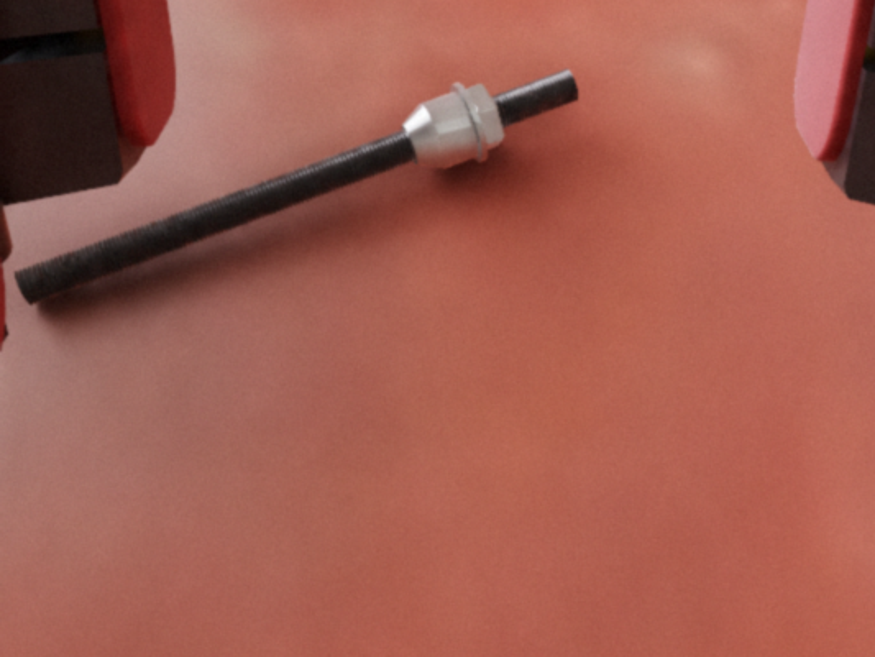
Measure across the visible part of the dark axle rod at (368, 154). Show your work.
True size ~ 13.8 cm
Endpoints: (14, 273), (575, 86)
Apparent size = sqrt((575 - 14)**2 + (273 - 86)**2) = 591 px
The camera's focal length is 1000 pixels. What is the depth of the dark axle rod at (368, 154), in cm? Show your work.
Distance from the camera = focal length * true size / apparent size = 1000 * 13.8 / 591 = 23.4 cm
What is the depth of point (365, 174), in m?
0.241
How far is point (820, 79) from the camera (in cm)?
14.4
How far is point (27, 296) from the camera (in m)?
0.225
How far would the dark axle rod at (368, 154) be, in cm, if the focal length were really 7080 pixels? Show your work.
Distance from the camera = focal length * true size / apparent size = 7080 * 13.8 / 591 = 165.3 cm
